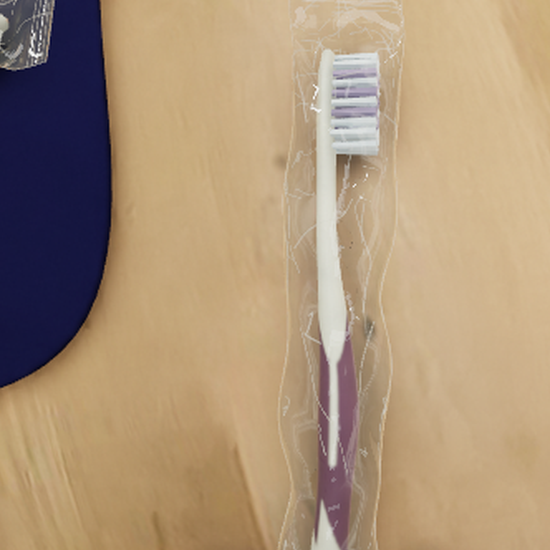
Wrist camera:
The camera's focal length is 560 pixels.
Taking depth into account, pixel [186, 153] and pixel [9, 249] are 0.056 m apart.
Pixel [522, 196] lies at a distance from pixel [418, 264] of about 0.032 m.
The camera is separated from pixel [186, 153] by 0.142 m.
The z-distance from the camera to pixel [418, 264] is 0.131 m.
